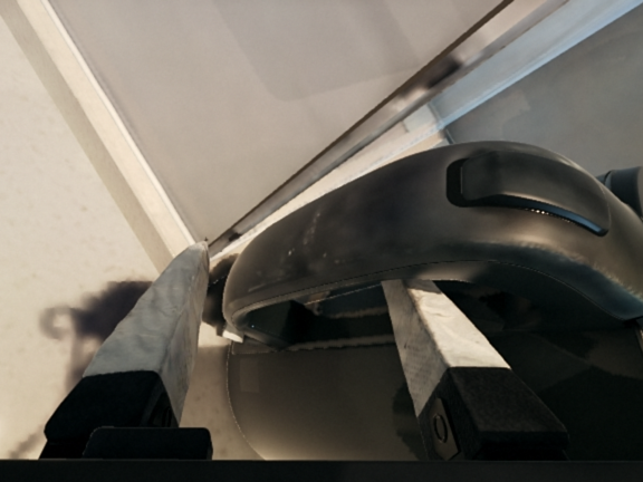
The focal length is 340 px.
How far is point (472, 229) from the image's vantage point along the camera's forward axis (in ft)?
0.227

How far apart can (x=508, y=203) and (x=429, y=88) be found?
0.040m

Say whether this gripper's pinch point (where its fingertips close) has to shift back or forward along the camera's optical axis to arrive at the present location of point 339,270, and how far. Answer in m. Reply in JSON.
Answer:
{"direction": "back", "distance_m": 0.035}

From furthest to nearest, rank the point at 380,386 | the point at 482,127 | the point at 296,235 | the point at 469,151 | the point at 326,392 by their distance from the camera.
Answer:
the point at 482,127, the point at 326,392, the point at 380,386, the point at 296,235, the point at 469,151

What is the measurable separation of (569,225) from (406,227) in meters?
0.028

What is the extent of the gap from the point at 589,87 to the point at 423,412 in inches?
17.63

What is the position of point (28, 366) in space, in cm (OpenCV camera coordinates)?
(-16.1, 6.9, 16.7)

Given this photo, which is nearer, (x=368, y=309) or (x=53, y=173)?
(x=368, y=309)

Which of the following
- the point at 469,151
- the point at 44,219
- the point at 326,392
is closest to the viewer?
the point at 469,151

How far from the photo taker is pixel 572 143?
0.422m

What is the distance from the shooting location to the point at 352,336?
0.146 metres

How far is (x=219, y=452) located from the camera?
0.713 feet

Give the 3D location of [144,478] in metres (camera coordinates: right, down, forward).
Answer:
(-0.023, 0.031, 0.041)

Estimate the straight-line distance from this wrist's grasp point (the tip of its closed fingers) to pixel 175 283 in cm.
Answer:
4.3

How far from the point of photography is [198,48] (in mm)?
134

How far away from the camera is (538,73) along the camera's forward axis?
412 millimetres

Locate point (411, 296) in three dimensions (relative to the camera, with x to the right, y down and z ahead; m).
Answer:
(0.024, 0.015, 0.099)

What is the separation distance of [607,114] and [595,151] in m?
0.039

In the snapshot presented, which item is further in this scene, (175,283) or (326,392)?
(326,392)

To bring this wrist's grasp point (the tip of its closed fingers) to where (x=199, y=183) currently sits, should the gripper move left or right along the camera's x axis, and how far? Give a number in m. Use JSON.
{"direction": "left", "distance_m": 0.055}

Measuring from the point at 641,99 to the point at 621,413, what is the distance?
1.385ft

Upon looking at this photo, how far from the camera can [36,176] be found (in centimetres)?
19.6

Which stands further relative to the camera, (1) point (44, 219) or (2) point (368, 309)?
(1) point (44, 219)

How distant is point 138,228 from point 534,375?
217 millimetres

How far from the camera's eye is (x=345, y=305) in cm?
15.9

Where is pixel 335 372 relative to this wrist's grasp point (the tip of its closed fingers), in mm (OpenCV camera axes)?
(17, 54, 30)

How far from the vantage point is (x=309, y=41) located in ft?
0.344
